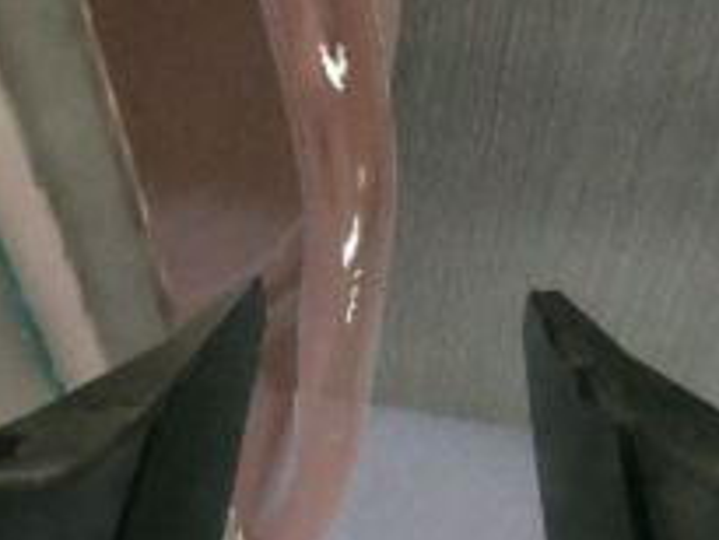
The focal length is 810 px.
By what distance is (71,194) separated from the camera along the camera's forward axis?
0.15 metres

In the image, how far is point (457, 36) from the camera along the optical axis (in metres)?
0.26

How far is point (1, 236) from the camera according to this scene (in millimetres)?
167

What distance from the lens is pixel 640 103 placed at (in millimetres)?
260

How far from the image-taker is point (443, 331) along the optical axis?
35.0cm

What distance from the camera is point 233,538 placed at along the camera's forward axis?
0.23 metres

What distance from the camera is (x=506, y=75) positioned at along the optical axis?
0.26 meters
